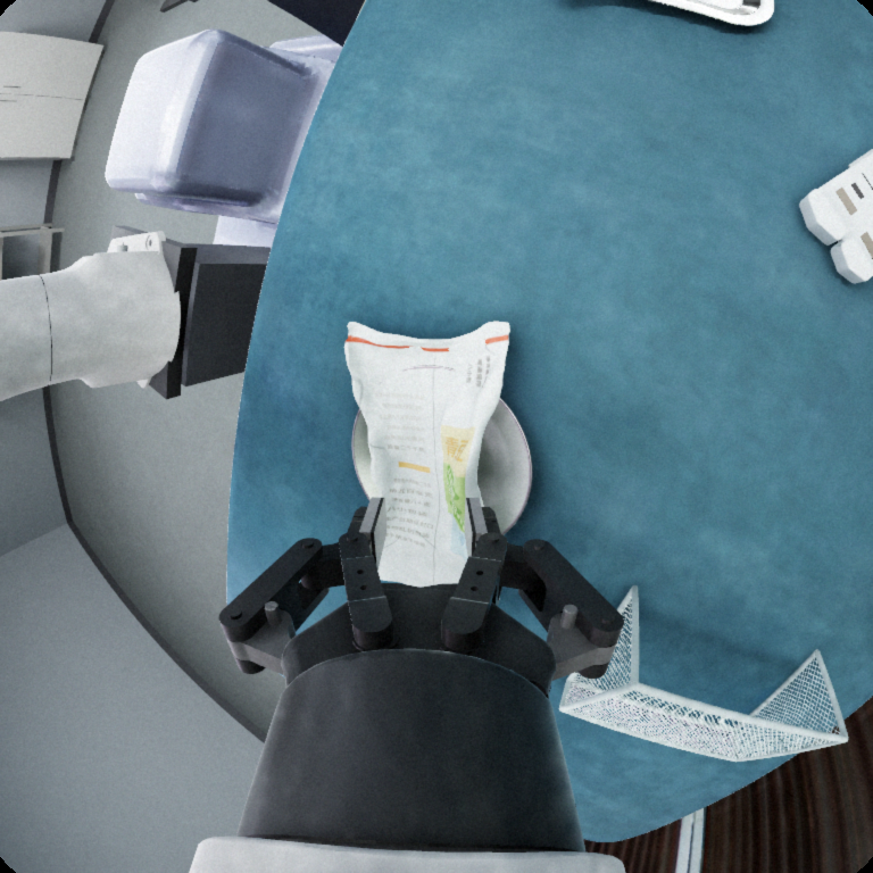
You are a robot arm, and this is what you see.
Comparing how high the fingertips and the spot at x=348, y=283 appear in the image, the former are lower.
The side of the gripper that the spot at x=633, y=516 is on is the right.
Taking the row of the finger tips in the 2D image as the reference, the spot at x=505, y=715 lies below it.
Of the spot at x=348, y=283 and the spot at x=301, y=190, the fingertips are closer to the spot at x=348, y=283.
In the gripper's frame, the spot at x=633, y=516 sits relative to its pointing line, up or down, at 2.3 cm down.
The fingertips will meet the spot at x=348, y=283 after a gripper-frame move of 5.8 cm left, 12.0 cm up and 12.2 cm forward.
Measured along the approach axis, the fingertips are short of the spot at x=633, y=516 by 3.4 cm.
